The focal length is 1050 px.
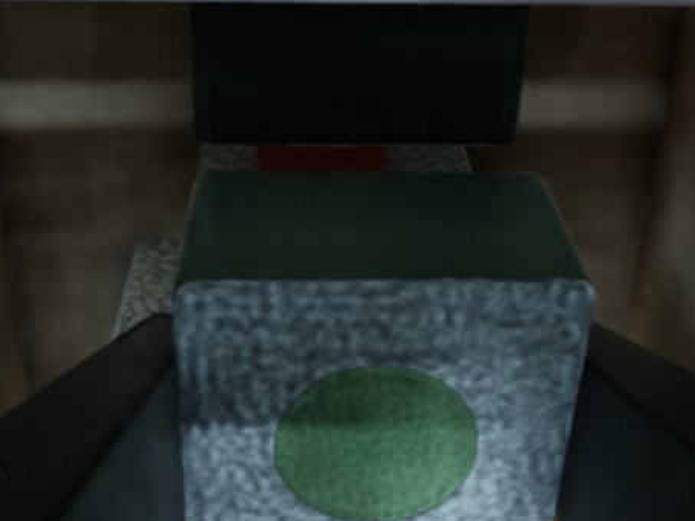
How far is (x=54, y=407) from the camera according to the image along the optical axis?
0.081 meters

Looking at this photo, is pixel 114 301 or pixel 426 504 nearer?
pixel 426 504

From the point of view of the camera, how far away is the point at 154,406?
0.284 feet

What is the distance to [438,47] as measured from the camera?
115 millimetres

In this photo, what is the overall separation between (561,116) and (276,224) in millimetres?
76

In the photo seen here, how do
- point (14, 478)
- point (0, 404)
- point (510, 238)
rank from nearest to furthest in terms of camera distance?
1. point (14, 478)
2. point (510, 238)
3. point (0, 404)

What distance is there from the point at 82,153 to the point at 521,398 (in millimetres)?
89

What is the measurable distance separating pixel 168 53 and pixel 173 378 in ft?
0.240

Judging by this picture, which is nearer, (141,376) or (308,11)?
(141,376)

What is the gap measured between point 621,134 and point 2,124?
9.4 centimetres

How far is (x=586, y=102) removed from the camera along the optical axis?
0.525ft

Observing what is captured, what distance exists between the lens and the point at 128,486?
80 millimetres

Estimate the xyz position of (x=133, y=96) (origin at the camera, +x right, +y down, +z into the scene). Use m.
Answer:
(-0.032, -0.024, 0.156)

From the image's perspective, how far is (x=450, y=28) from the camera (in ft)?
0.375

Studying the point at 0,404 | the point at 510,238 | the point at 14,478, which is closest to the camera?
the point at 14,478

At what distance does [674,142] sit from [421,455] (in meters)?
0.080

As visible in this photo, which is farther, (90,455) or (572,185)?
(572,185)

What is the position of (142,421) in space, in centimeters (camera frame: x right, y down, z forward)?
(-1.6, 1.3, 8.3)

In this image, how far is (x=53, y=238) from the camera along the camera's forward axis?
0.166 meters

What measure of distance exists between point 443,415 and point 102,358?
3.1 centimetres

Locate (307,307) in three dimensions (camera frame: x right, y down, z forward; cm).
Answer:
(-0.3, 0.4, 9.0)

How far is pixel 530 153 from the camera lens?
16.4cm

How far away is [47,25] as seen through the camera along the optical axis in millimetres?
150
